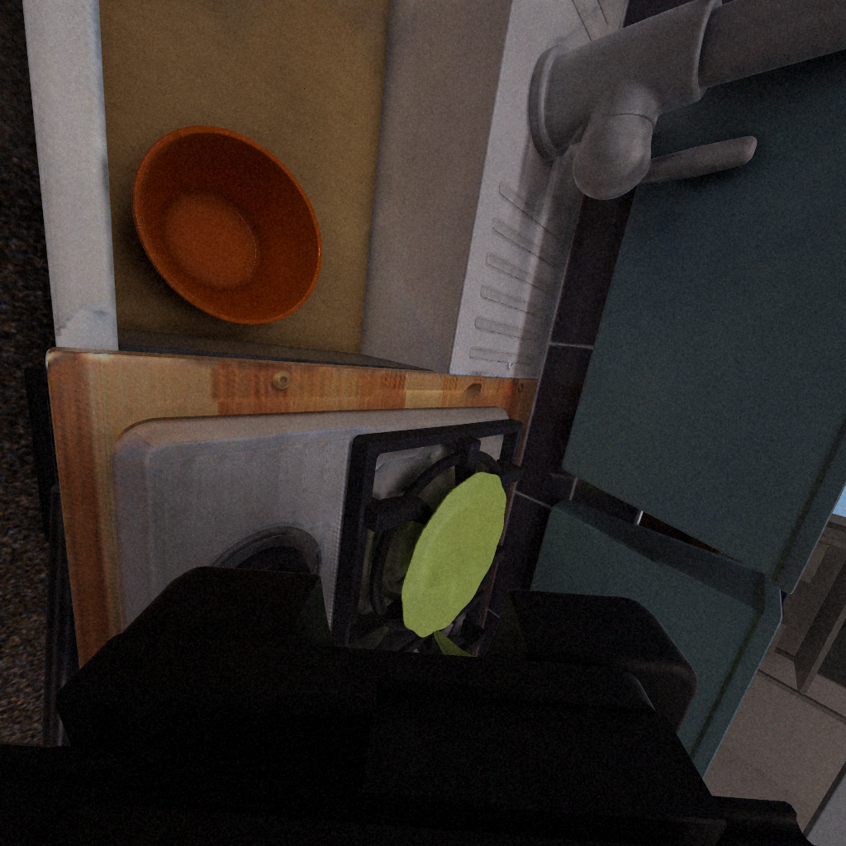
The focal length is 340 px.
pointing at the yellow green plate at <470, 524>: required horizontal and vertical move
=> Right 0.032 m, up 0.009 m
in my own camera frame should I move up or down so I'm pointing straight at the orange-brown bowl at <203, 240>
=> Up
On the wrist camera, does the arm need to shift up or down to be pointed dead at the tap lever at <614, 161>?
=> Up
Please say if the orange-brown bowl at <203, 240> is on the left or right of the tool.
=> Left
How far apart sideways are the gripper tips and the tap lever at <614, 161>, and in what direction?
=> Right 0.097 m
Along the direction of approach, how far does the yellow green plate at <470, 524> lie ahead of the tips?
=> 0.068 m
Is the gripper currently to the right of pixel <247, 128>, so that it must move left? True or false?
=> True
